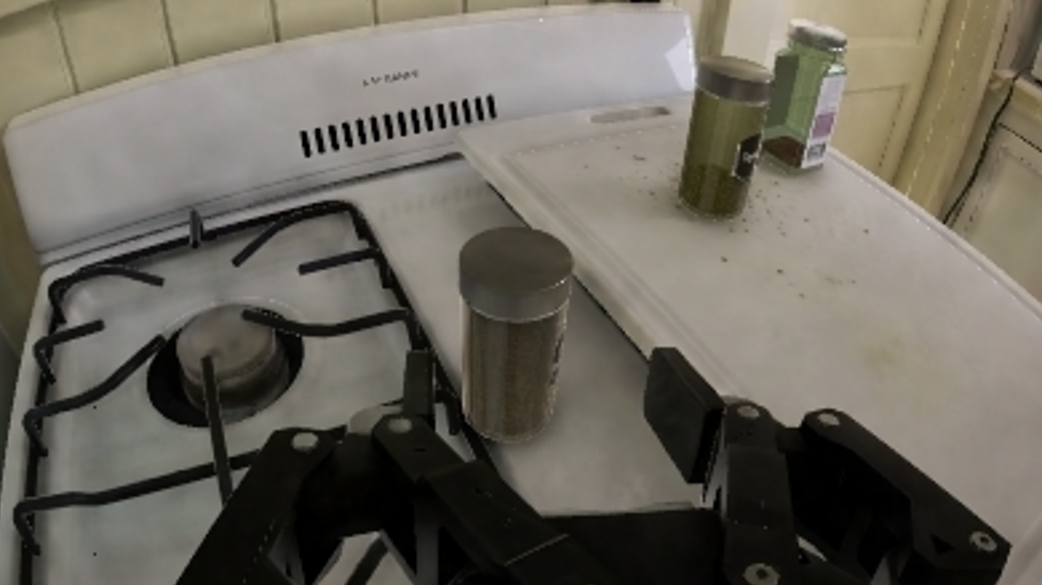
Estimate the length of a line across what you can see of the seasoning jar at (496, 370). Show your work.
Actual size ≈ 4.0 cm
Opposite edges: (462, 368), (558, 375)
Apparent size = √((558 − 462)² + (375 − 368)²) = 96 px
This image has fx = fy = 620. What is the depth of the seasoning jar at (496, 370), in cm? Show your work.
Distance from the camera = focal length × actual size ÷ apparent size = 620 × 4.0 ÷ 96 = 25.8 cm
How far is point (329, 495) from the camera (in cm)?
11.0
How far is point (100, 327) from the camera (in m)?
0.305
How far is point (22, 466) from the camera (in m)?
0.265
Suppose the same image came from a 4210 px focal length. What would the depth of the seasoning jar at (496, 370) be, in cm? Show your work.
Distance from the camera = focal length × actual size ÷ apparent size = 4210 × 4.0 ÷ 96 = 175.4 cm
